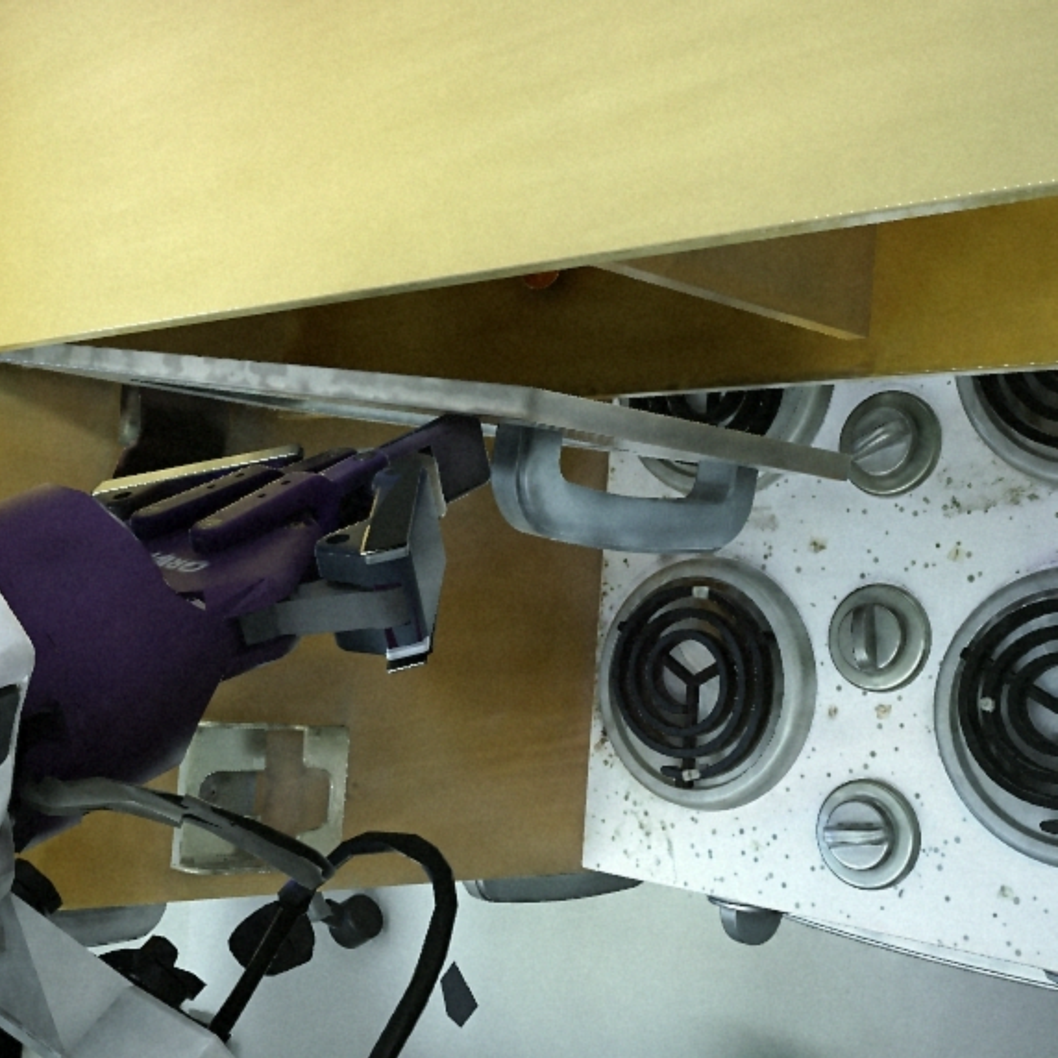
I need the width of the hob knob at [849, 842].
1.3 in
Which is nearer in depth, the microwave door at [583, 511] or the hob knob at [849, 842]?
The microwave door
